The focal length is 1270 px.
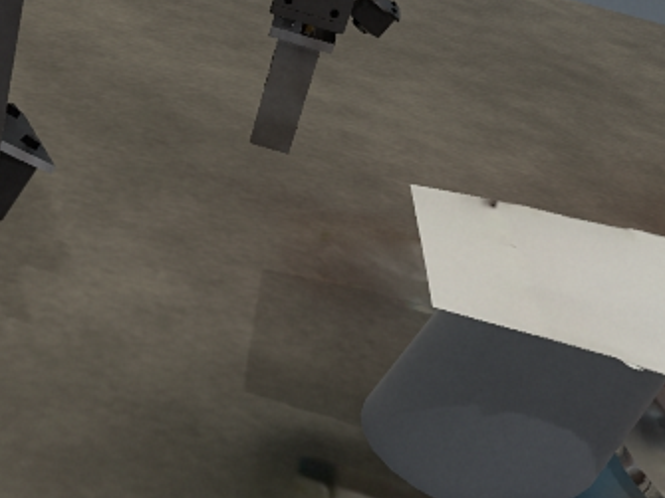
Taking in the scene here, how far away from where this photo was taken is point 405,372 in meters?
1.207

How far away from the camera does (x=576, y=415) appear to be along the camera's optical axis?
3.572 ft

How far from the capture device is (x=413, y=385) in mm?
1186

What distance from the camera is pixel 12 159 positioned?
0.267 m

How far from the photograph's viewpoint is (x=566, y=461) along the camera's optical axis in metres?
1.143

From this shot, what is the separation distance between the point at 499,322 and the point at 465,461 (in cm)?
26.2

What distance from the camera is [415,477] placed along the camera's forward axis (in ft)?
3.974

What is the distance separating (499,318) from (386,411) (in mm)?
315

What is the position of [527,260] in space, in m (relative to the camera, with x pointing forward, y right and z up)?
(1.068, 0.161, -0.010)

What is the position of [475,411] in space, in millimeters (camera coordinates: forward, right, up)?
(1123, 125, -143)

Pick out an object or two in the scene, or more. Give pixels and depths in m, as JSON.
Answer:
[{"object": "white board", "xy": [618, 284], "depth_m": 1.064}]

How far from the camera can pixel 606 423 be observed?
43.52 inches

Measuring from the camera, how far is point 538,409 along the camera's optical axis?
42.88 inches
